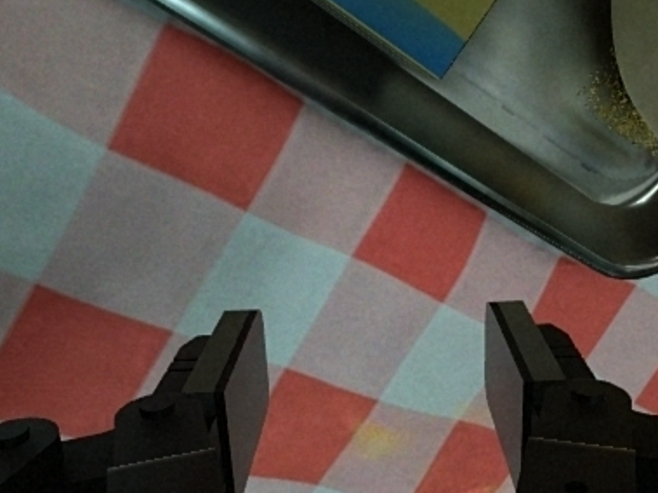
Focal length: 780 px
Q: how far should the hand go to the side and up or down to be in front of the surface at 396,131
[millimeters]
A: right by 6 and up by 34
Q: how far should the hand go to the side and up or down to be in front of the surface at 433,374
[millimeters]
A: right by 21 and down by 59
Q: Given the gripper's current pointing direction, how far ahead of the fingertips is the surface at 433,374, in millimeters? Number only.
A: 113
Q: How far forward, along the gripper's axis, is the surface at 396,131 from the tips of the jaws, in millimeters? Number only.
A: 70
